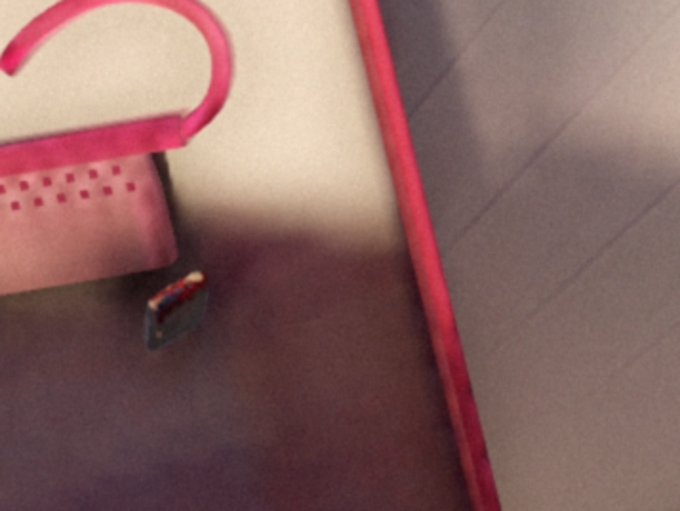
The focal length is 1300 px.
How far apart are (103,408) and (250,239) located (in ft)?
0.093

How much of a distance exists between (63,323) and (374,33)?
2.52 inches

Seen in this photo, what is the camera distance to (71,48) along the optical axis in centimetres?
16.0

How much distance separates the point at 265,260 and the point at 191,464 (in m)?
0.028

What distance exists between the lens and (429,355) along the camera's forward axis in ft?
0.539

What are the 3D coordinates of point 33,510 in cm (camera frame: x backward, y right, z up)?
(-16.5, -3.9, -3.2)

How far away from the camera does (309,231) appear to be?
16.2 centimetres

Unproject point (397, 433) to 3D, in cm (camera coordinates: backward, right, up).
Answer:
(-16.4, 0.7, -2.2)

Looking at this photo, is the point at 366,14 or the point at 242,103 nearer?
the point at 366,14

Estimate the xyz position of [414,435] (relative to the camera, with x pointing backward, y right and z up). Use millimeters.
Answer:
(-164, 9, -23)

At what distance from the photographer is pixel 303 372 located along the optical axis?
16.3cm

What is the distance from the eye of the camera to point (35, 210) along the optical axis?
0.492ft

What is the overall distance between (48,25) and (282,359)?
1.94 inches

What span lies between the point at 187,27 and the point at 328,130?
0.021 m

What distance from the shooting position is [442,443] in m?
0.164

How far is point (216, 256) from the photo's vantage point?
162 mm

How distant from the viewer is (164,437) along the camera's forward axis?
0.164 meters

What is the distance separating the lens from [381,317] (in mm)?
163

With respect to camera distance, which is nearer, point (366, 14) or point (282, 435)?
point (366, 14)

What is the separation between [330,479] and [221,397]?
0.68 inches
